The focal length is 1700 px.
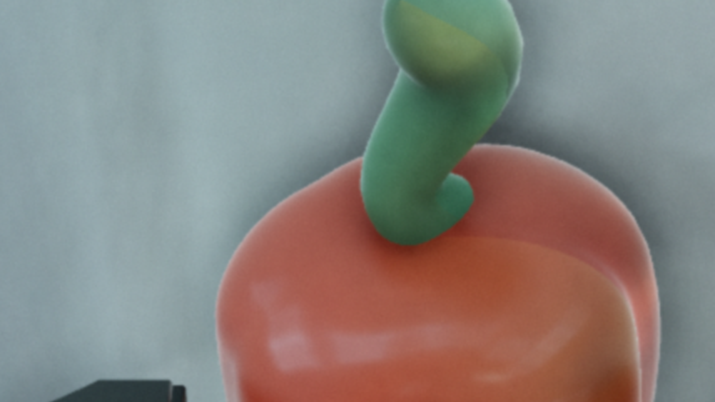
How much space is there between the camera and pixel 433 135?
0.097m

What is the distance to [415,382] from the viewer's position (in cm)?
9.5

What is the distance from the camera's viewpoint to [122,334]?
5.15 inches

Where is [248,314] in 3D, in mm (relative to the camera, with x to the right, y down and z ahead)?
(-7, 7, 103)

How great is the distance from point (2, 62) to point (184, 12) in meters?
0.015

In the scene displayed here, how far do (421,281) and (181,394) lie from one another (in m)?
0.019

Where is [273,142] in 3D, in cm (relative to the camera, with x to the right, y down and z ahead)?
(-0.6, -0.4, 12.3)

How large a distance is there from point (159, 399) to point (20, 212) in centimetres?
1.9

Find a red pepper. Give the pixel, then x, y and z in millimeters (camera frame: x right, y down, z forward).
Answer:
[438,271], at (5, 4, 99)

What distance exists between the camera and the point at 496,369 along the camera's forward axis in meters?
0.094

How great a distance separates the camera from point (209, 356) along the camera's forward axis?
5.29 inches

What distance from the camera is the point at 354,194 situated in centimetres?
10.7

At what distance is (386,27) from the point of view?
0.303ft

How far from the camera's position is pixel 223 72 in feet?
0.398
